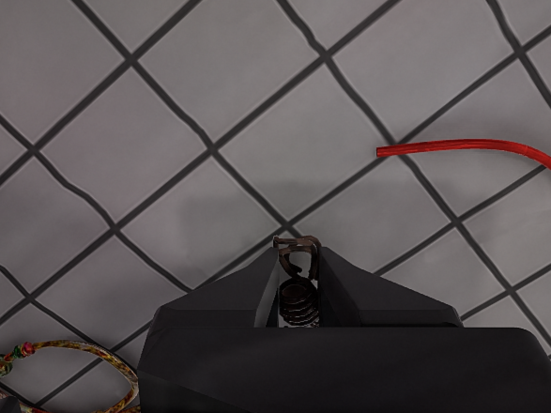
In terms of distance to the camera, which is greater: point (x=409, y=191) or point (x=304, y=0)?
point (x=409, y=191)

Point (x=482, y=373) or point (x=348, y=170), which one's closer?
point (x=482, y=373)

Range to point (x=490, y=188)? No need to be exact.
roughly 7 inches

